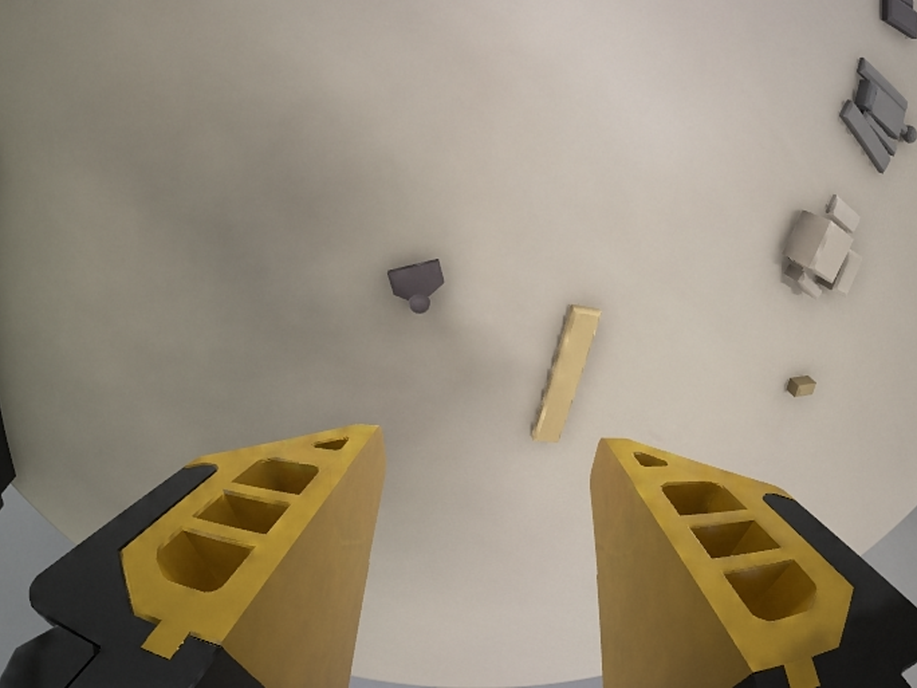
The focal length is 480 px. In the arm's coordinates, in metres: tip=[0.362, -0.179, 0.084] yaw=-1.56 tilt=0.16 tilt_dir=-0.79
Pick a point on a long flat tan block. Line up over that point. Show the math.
Long flat tan block: at (571, 372)
Where the gripper would land: (468, 323)
Gap right in the picture ≈ 0.034 m
Gap up in the picture ≈ -0.015 m
Picture right, in the arm's axes = (cos(yaw), sin(yaw)) = (cos(-1.56), sin(-1.56)) = (0.011, -1.000)
Picture up, in the arm's axes = (-sin(yaw), cos(yaw)) = (1.000, 0.011)
Move = gap right × picture right + gap up × picture up = 0.034 × (0.011, -1.000) + (-0.015) × (1.000, 0.011) = (-0.015, -0.034) m
Target = tip + move = (0.362, -0.179) + (-0.015, -0.034) = (0.347, -0.213) m
Length of the move = √((-0.015)² + (-0.034)²) = 0.037 m
Already lined up (within 0.02 m)? 0.037 ≥ 0.02, so no
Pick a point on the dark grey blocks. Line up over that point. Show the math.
Dark grey blocks: at (896, 18)
Where the gripper would land: (468, 323)
Gap right in the picture ≈ 0.157 m
Gap up in the picture ≈ 0.127 m
Picture right, in the arm's axes = (cos(yaw), sin(yaw)) = (cos(-1.56), sin(-1.56)) = (0.011, -1.000)
Picture up, in the arm's axes = (-sin(yaw), cos(yaw)) = (1.000, 0.011)
Move = gap right × picture right + gap up × picture up = 0.157 × (0.011, -1.000) + 0.127 × (1.000, 0.011) = (0.129, -0.156) m
Target = tip + move = (0.362, -0.179) + (0.129, -0.156) = (0.491, -0.335) m
Length of the move = √(0.129² + (-0.156)²) = 0.202 m
Already lined up (within 0.02 m)? 0.202 ≥ 0.02, so no
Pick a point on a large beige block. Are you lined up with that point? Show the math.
Large beige block: at (811, 231)
Where the gripper would land: (468, 323)
Gap right in the picture ≈ 0.115 m
Gap up in the picture ≈ 0.038 m
Picture right, in the arm's axes = (cos(yaw), sin(yaw)) = (cos(-1.56), sin(-1.56)) = (0.011, -1.000)
Picture up, in the arm's axes = (-sin(yaw), cos(yaw)) = (1.000, 0.011)
Move = gap right × picture right + gap up × picture up = 0.115 × (0.011, -1.000) + 0.038 × (1.000, 0.011) = (0.039, -0.115) m
Target = tip + move = (0.362, -0.179) + (0.039, -0.115) = (0.401, -0.294) m
Length of the move = √(0.039² + (-0.115)²) = 0.121 m
Lined up (within 0.02 m)? 0.121 ≥ 0.02, so no
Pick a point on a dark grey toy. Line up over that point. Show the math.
Dark grey toy: at (878, 109)
Where the gripper would land: (468, 323)
Gap right in the picture ≈ 0.148 m
Gap up in the picture ≈ 0.087 m
Picture right, in the arm's axes = (cos(yaw), sin(yaw)) = (cos(-1.56), sin(-1.56)) = (0.011, -1.000)
Picture up, in the arm's axes = (-sin(yaw), cos(yaw)) = (1.000, 0.011)
Move = gap right × picture right + gap up × picture up = 0.148 × (0.011, -1.000) + 0.087 × (1.000, 0.011) = (0.089, -0.147) m
Target = tip + move = (0.362, -0.179) + (0.089, -0.147) = (0.451, -0.326) m
Length of the move = √(0.089² + (-0.147)²) = 0.172 m
Already lined up (within 0.02 m)? 0.172 ≥ 0.02, so no
